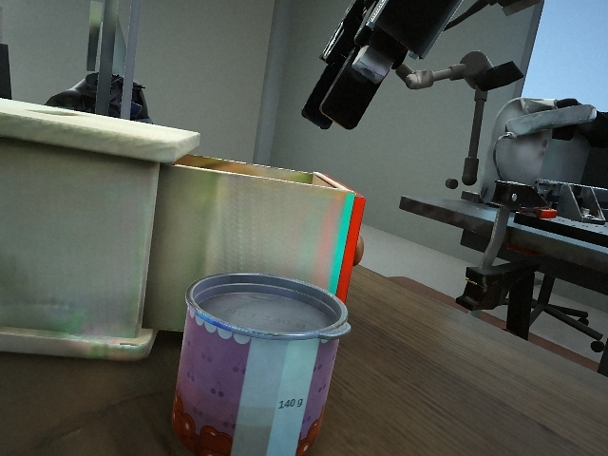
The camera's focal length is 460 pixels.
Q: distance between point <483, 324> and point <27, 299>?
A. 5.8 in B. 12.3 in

B

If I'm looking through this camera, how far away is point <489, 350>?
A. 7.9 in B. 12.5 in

B

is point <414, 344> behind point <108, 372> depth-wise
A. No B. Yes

B

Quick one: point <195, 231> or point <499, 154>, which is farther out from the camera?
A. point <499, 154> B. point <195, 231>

A

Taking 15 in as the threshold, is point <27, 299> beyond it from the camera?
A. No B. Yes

A

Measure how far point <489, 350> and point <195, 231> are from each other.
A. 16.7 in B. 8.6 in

B

